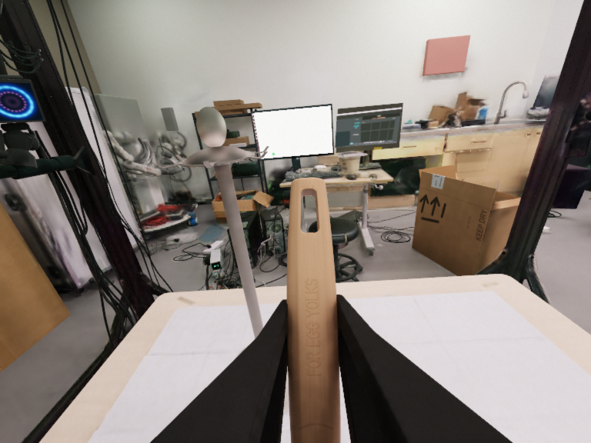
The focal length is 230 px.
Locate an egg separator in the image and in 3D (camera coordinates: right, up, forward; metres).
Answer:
[302,332], at (0.003, -0.047, 0.097)

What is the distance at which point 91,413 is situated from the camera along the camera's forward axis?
1.297ft

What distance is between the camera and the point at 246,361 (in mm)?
64

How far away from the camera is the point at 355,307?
1.773 ft

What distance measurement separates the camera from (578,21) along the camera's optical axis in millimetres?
818

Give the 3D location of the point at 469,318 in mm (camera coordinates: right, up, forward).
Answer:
(370, -206, 486)

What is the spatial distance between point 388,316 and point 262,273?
1338 millimetres

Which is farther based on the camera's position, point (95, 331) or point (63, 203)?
point (95, 331)

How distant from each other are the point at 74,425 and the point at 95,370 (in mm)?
997

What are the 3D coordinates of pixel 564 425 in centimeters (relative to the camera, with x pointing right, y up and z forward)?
(36.9, -28.0, 31.3)

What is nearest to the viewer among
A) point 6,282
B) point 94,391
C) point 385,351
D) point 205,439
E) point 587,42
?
point 205,439

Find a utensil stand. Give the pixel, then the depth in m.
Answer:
(212, 125), 0.235 m

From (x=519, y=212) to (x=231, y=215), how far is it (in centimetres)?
142.8

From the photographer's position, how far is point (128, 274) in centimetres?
118.8

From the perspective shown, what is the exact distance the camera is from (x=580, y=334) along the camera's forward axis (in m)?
0.453

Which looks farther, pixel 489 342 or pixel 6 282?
pixel 6 282

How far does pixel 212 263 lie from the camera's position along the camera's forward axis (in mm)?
1665

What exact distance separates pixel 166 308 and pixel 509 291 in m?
0.887

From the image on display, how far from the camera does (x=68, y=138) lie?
93.8 centimetres
